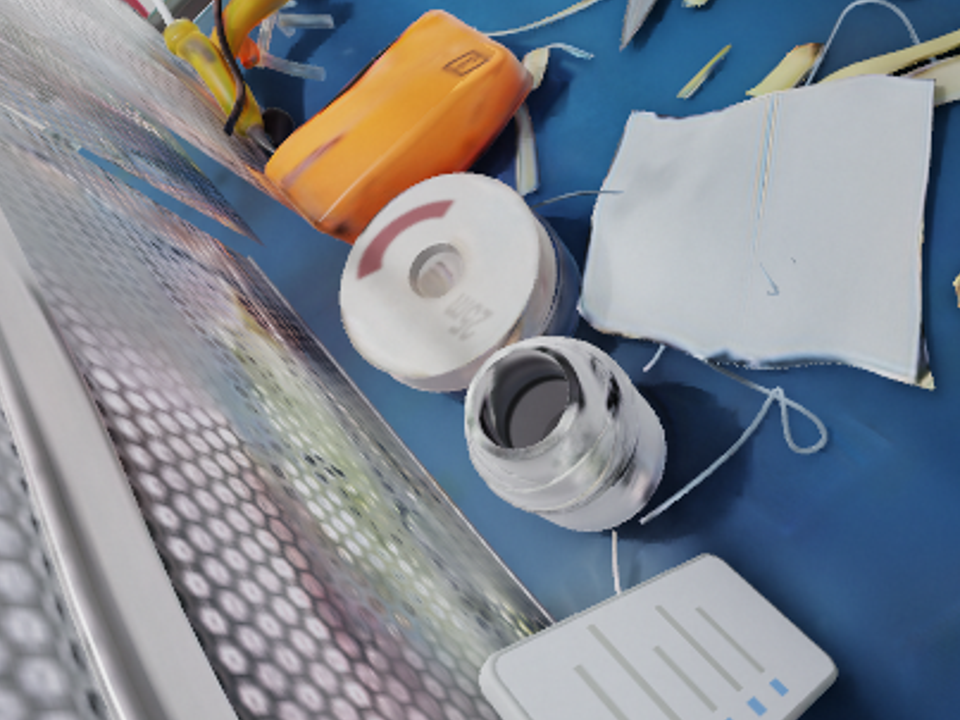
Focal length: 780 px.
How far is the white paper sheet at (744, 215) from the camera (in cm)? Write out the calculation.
Actual size ≈ 16.6 cm
Endpoints: (597, 201), (921, 232)
Size in the image = √((921 - 597)² + (232 - 201)²) = 325 px
Distance from the camera = focal length × actual size / size in the image = 780 × 16.6 / 325 = 39.8 cm
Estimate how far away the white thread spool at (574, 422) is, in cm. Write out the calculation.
Actual size ≈ 7.5 cm
Endpoints: (500, 497), (623, 374)
Size in the image = √((623 - 500)² + (497 - 374)²) = 174 px
Distance from the camera = focal length × actual size / size in the image = 780 × 7.5 / 174 = 33.6 cm
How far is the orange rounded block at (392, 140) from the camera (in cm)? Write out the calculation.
Actual size ≈ 15.6 cm
Endpoints: (307, 220), (498, 43)
Size in the image = √((498 - 307)² + (220 - 43)²) = 260 px
Distance from the camera = focal length × actual size / size in the image = 780 × 15.6 / 260 = 46.8 cm
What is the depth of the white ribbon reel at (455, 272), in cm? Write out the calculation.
Actual size ≈ 11.5 cm
Endpoints: (356, 350), (531, 214)
Size in the image = √((531 - 356)² + (350 - 214)²) = 222 px
Distance from the camera = focal length × actual size / size in the image = 780 × 11.5 / 222 = 40.4 cm
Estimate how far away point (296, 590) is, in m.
0.223
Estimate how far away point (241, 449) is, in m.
0.269
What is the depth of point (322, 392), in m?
0.410
